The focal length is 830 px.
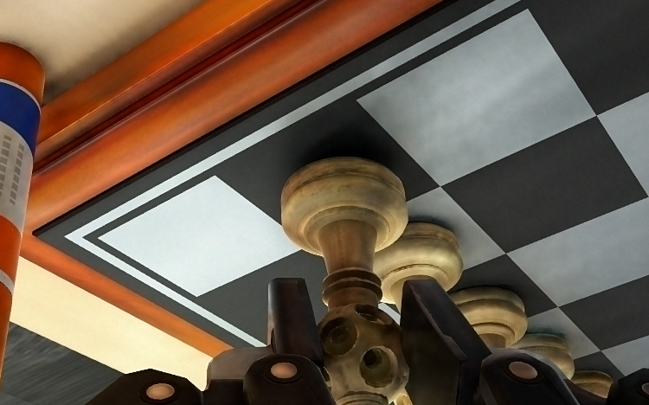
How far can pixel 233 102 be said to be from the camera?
17.9 centimetres

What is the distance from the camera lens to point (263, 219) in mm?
212

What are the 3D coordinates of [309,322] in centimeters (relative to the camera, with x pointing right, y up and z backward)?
(-0.3, -2.1, -14.6)

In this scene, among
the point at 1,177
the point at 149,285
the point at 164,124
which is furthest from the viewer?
the point at 149,285

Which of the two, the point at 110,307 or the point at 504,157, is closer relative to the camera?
the point at 504,157

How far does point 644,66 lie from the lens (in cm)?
18.1

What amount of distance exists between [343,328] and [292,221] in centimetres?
3.1

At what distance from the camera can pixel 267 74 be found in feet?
0.571

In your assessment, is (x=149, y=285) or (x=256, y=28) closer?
(x=256, y=28)

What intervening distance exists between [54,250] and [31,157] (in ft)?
0.159

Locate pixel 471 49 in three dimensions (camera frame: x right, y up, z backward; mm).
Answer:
(30, 31, -172)

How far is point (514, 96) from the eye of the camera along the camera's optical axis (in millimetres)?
184

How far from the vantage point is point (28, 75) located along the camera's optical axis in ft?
0.597

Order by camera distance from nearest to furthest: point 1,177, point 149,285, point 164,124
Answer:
point 1,177
point 164,124
point 149,285

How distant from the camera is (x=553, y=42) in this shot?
0.173 m

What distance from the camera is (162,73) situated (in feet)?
0.582

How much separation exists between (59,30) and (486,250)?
12.7cm

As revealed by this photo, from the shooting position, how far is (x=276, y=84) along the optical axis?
17.6 cm

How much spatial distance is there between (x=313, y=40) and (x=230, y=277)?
0.087 m

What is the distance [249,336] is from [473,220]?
8.3 centimetres

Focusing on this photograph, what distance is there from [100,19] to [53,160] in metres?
0.036

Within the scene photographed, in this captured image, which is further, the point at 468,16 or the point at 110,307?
the point at 110,307

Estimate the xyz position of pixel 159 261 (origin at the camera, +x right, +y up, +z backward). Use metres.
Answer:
(-0.045, -0.016, -0.223)
